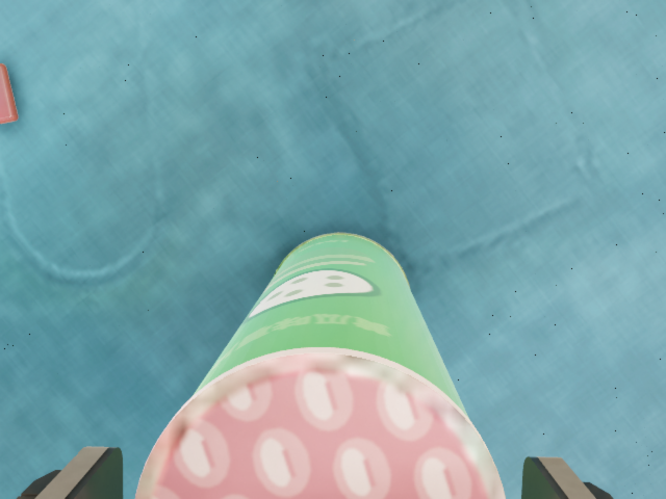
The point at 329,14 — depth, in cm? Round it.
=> The camera is 30 cm from the point at 329,14.
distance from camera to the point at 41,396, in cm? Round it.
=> It's about 32 cm away.
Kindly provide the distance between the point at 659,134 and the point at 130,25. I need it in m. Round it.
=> Roughly 0.26 m in a straight line.
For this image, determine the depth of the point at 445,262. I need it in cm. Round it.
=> Looks like 32 cm.
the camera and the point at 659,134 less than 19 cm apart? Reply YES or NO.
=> NO.
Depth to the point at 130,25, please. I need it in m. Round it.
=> Approximately 0.31 m.
